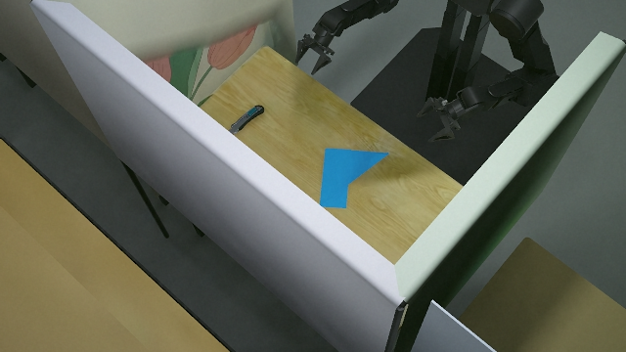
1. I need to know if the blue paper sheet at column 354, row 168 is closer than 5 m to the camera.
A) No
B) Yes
B
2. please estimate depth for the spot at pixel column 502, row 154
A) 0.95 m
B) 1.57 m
B
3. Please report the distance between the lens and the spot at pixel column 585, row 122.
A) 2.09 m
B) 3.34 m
B
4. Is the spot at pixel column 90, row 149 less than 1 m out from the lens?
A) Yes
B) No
B
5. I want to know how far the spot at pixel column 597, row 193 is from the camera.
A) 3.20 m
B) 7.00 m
A
